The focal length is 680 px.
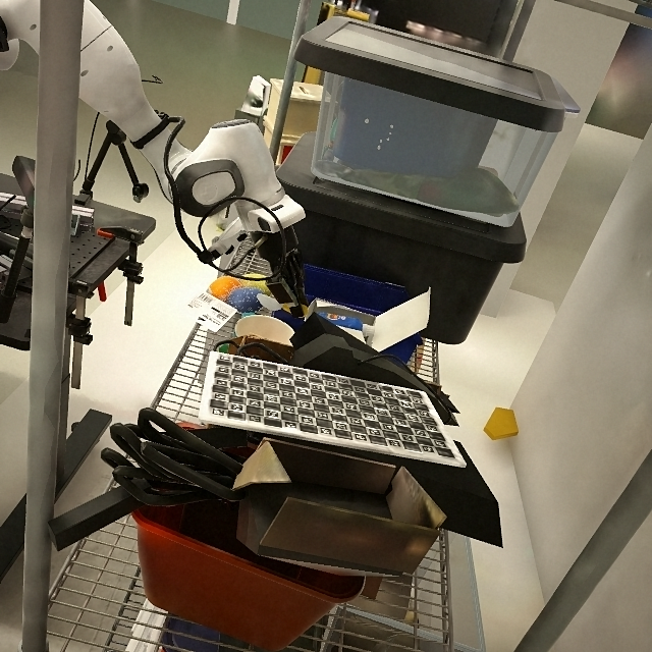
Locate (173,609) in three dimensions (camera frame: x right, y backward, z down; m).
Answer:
(-0.189, -0.846, 0.353)

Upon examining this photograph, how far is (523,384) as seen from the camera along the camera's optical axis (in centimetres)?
259.3

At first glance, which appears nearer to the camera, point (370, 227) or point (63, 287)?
point (63, 287)

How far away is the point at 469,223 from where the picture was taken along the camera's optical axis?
146.7 cm

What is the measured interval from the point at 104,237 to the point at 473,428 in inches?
63.91

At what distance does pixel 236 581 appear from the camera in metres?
0.747

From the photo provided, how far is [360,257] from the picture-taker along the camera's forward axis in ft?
4.938

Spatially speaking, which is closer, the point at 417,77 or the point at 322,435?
the point at 322,435

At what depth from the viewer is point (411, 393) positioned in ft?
2.992

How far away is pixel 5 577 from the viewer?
164.2 centimetres

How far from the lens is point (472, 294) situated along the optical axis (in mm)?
1504

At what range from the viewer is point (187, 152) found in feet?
3.814

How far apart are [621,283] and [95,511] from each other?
1.755 meters

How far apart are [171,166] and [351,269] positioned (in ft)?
1.726

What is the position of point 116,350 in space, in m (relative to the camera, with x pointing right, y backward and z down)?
(-0.758, -2.464, 0.090)

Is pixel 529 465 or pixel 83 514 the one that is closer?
pixel 83 514

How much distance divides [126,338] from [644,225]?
1.790m
